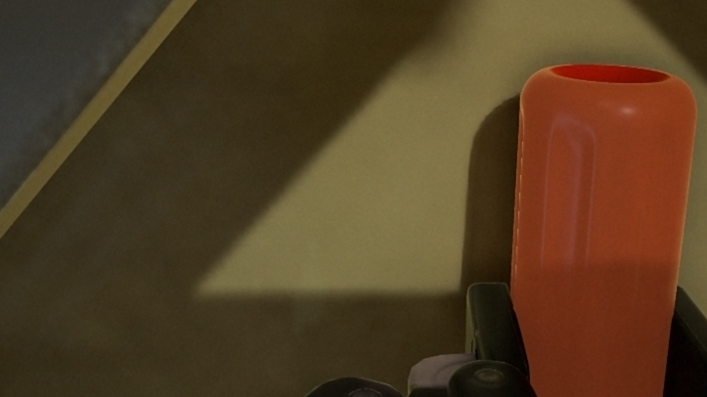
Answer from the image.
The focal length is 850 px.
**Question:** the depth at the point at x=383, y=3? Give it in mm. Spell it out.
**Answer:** One hundred fifty-nine millimetres.

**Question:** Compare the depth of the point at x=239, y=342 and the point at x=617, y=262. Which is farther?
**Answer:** The point at x=239, y=342.

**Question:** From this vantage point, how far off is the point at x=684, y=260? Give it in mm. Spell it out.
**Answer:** One hundred eighty-one millimetres.

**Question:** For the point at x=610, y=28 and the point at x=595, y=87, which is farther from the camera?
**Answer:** The point at x=610, y=28.

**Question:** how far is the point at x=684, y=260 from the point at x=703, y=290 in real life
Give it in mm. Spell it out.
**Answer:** Ten millimetres.

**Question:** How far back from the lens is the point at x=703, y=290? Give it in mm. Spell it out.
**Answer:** One hundred eighty-five millimetres.

